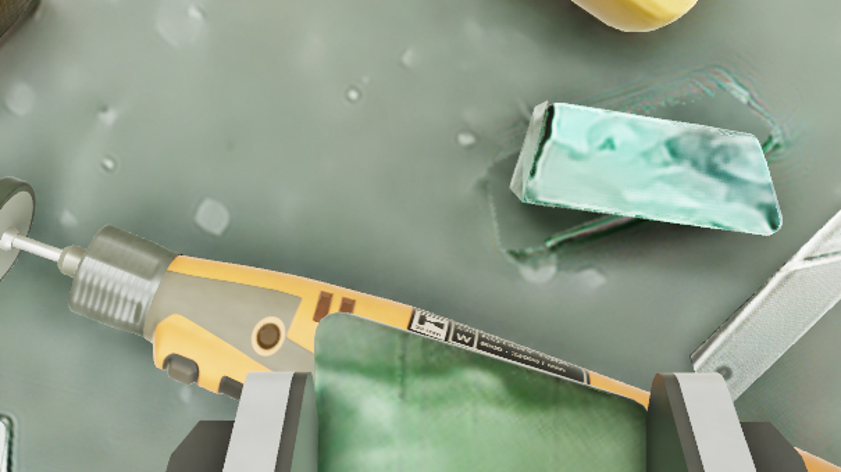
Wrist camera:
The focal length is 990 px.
The lateral correction needed for the teal block seen at column 681, row 161 is to the right.
The teal block seen at column 681, row 161 lies ahead of the gripper tips, along the gripper axis, by 0.128 meters.
